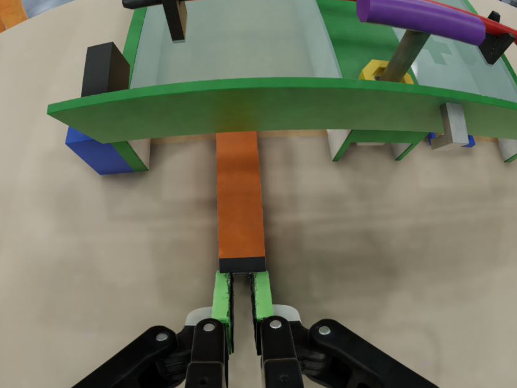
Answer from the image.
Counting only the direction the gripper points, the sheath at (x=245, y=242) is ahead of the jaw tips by 7 mm.
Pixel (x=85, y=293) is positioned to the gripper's left.
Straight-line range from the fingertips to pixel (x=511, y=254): 223 mm.
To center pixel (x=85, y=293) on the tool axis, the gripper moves 101 mm left and 18 mm down.
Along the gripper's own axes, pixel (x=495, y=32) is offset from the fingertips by 199 mm right, 173 mm up and 48 mm forward.
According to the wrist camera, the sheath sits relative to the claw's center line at 24 mm up.
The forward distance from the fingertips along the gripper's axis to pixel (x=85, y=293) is 9 mm.
